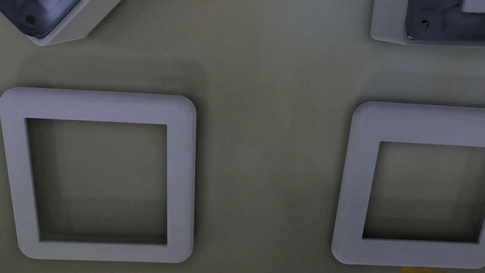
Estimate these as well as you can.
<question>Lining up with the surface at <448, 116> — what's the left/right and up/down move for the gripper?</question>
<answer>Right by 10.2 cm and up by 1.9 cm</answer>
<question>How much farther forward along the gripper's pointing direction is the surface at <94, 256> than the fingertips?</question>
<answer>Approx. 7.1 cm</answer>
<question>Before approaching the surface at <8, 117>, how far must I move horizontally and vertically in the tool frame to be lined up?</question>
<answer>Left by 9.8 cm and up by 2.2 cm</answer>
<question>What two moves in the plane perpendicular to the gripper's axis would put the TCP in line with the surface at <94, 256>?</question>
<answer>Left by 6.9 cm and down by 5.0 cm</answer>
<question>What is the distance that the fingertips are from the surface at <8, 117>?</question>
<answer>Approx. 12.7 cm</answer>
